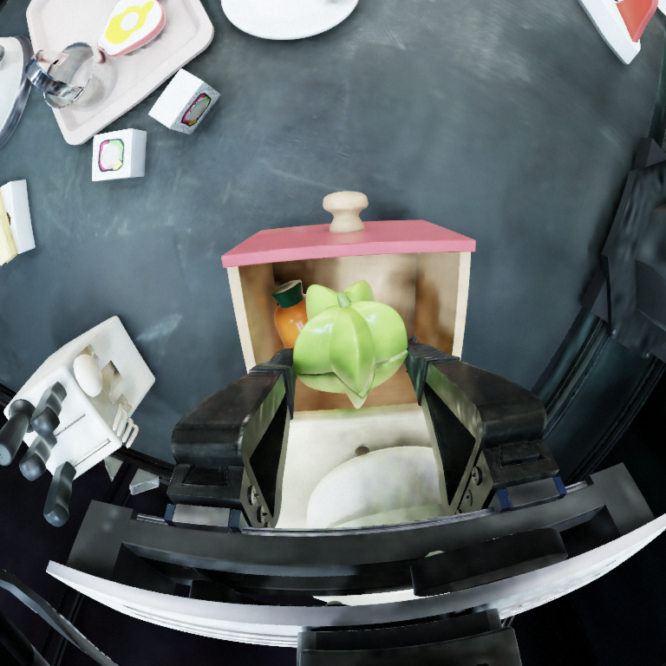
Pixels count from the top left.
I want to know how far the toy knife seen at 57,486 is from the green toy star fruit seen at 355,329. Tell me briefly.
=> About 20.3 cm, straight-line.
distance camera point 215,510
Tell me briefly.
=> It's about 6.5 cm away.
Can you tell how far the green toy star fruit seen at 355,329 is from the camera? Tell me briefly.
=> About 11.5 cm.
